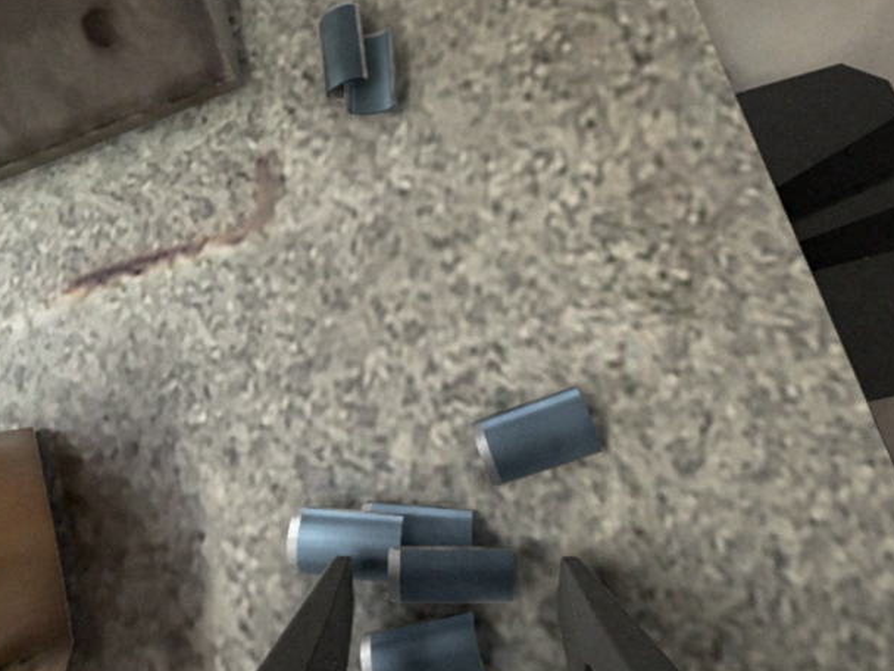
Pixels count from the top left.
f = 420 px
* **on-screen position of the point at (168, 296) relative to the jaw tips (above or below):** Above
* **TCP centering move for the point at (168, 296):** Left 0.07 m and up 0.04 m
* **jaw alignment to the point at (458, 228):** Right 0.00 m and up 0.06 m
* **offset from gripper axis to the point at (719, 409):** Right 0.05 m and up 0.03 m
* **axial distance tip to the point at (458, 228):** 0.04 m
